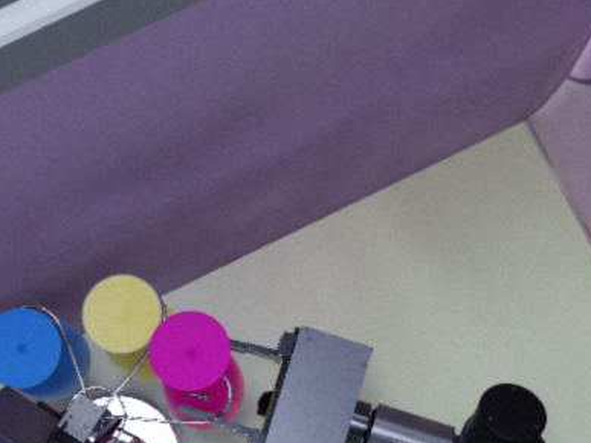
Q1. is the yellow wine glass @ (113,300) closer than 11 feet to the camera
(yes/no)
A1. Yes

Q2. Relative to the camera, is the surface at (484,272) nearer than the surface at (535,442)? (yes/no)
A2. No

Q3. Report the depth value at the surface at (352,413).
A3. 6 feet

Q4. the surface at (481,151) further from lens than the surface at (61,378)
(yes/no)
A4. Yes

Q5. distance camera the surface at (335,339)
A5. 6 feet

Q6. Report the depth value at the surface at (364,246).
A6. 7 feet

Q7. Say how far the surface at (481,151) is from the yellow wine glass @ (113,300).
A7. 2 feet

